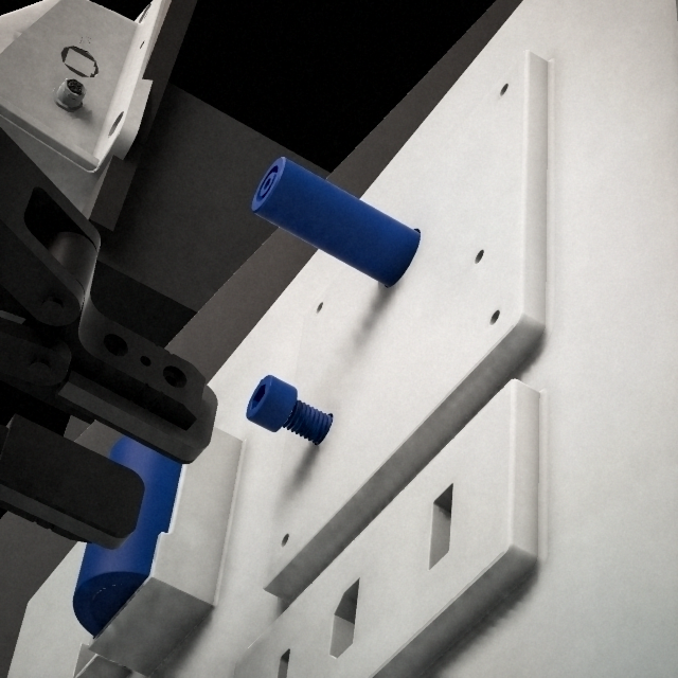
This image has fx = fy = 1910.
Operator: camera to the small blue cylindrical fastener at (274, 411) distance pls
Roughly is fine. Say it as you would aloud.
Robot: Forty-eight centimetres
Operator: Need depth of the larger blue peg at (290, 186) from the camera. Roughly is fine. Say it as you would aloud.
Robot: Forty-eight centimetres
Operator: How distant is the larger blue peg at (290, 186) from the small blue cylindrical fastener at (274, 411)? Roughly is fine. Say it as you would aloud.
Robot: Six centimetres
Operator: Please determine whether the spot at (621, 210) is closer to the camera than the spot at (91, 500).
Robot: Yes
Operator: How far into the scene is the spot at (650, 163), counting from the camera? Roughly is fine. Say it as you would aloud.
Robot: Forty-one centimetres
